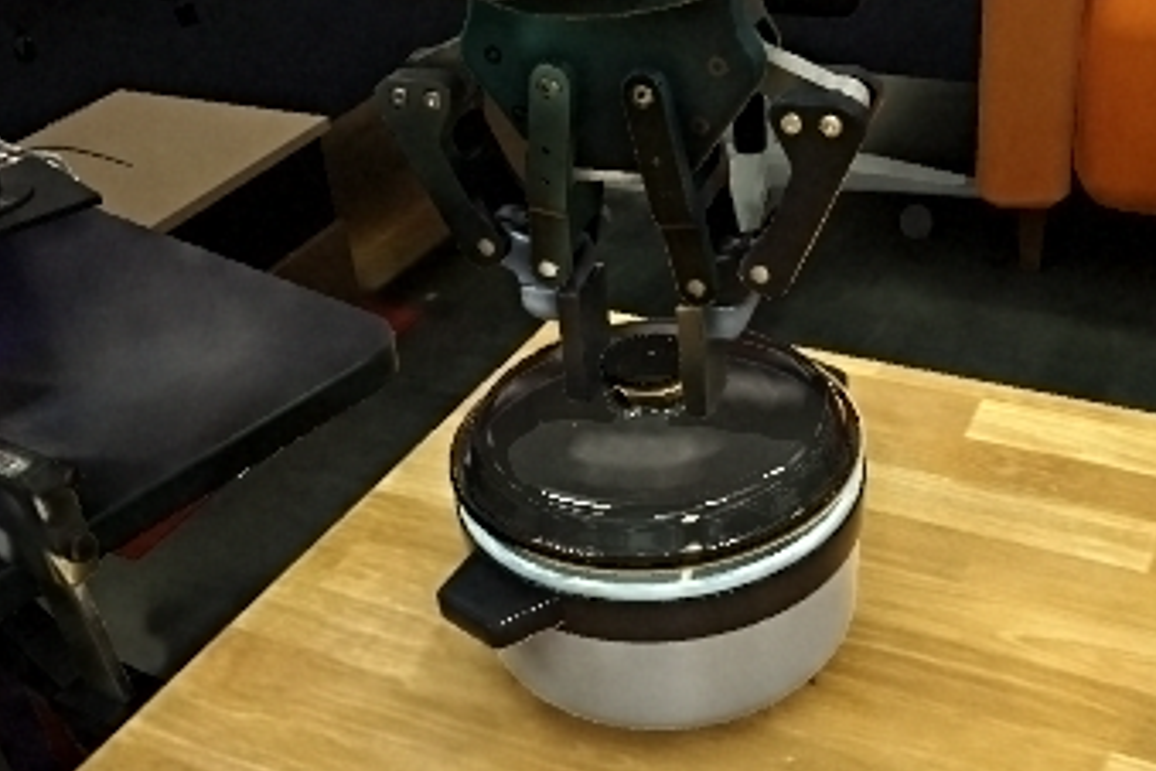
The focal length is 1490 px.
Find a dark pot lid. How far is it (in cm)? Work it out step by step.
Location: (765, 455)
Edge pixels: (450, 445), (866, 445)
Span in pixels = 866 - 450 = 416 px
Actual span ~ 12.5 cm
Distance = focal length * actual span / span in pixels = 1490 * 12.5 / 416 = 44.8 cm
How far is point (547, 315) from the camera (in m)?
0.429
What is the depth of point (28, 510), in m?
0.441
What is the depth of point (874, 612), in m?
0.479
